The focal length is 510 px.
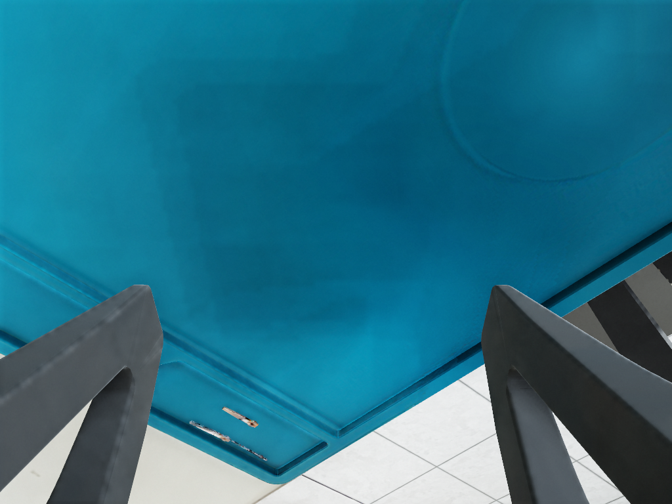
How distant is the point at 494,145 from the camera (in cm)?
10.4

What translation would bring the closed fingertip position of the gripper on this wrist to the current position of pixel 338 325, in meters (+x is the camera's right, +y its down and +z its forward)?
(0.003, 0.008, 0.037)

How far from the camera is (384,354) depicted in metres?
0.14

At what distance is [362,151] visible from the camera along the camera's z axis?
10.4 cm

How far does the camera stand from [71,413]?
6.6cm

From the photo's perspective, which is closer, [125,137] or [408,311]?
[125,137]

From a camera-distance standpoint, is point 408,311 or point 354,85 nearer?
point 354,85

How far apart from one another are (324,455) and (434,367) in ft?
0.16

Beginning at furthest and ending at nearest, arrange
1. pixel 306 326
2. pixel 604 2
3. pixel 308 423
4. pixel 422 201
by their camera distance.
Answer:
1. pixel 308 423
2. pixel 306 326
3. pixel 422 201
4. pixel 604 2

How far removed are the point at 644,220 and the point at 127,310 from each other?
4.30 inches

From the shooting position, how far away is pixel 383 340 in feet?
0.45

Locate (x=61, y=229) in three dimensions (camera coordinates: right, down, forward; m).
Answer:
(-0.061, -0.005, 0.113)

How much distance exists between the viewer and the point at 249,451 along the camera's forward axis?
163 mm

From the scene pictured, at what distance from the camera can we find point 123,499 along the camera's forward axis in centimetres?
8.1

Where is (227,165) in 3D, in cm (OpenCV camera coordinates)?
(-2.2, -1.8, 10.5)

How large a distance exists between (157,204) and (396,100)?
55mm

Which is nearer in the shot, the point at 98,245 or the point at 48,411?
the point at 48,411

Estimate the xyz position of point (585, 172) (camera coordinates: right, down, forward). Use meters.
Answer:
(0.052, -0.017, 0.108)

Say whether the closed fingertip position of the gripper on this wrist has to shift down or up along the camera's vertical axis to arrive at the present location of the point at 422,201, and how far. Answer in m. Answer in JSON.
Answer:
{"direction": "up", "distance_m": 0.022}

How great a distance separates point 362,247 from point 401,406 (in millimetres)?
57

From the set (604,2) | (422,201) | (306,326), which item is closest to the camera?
(604,2)

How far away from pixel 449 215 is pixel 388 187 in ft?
0.05

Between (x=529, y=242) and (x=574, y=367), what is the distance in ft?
0.20

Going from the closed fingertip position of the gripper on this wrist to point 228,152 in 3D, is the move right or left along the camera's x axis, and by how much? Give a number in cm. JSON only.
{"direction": "left", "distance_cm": 1.9}

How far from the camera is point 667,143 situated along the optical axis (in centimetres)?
10.4

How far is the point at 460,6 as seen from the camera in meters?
0.09

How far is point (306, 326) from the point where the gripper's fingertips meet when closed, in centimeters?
3.8
